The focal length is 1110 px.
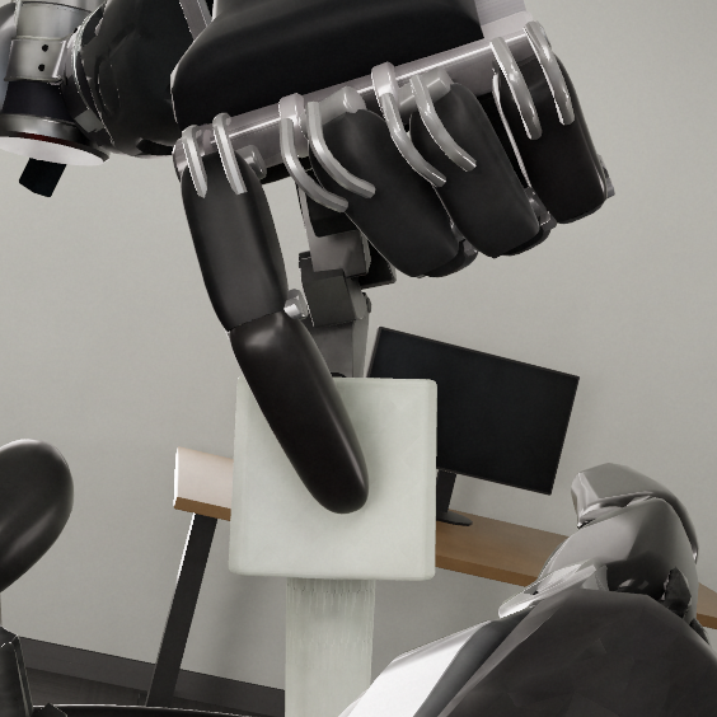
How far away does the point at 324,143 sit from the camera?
192 millimetres

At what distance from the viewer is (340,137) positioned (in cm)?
20.0

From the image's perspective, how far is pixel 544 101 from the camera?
20.4cm

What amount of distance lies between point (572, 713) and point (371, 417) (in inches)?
5.29

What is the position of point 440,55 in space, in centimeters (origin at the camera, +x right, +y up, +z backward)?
(1.6, 5.8, -20.9)

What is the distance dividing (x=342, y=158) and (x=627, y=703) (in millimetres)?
127

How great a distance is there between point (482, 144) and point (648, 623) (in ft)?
0.386

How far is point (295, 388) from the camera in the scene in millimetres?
203

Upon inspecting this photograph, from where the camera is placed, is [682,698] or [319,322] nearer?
[682,698]

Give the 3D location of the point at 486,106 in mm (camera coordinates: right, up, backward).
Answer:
(29, 57, -245)

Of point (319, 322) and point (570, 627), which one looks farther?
point (319, 322)

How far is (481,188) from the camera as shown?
0.207 metres

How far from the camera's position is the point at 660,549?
13.0cm

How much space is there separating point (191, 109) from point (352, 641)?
0.380ft

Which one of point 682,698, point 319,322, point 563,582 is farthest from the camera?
point 319,322

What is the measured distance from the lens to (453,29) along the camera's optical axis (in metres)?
0.206

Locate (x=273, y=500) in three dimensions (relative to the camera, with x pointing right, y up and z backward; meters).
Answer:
(-0.017, -0.028, -0.225)

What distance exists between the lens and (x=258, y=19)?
213mm

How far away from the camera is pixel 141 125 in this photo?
41.0 centimetres

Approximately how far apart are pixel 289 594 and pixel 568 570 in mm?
123

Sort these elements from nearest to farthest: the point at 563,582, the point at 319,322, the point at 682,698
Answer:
the point at 682,698 → the point at 563,582 → the point at 319,322

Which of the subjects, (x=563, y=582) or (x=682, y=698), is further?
(x=563, y=582)

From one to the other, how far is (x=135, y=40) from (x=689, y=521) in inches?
11.57
